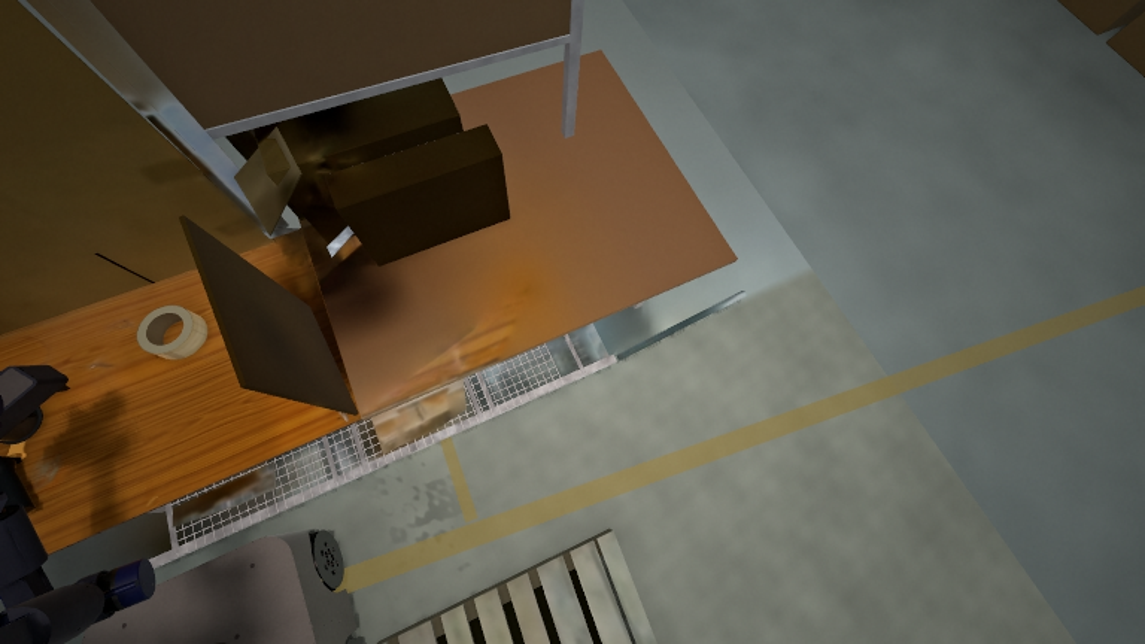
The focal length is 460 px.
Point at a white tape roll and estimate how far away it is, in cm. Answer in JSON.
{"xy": [152, 336], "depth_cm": 101.8}
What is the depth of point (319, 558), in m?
1.425
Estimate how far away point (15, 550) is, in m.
0.650
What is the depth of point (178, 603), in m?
1.243
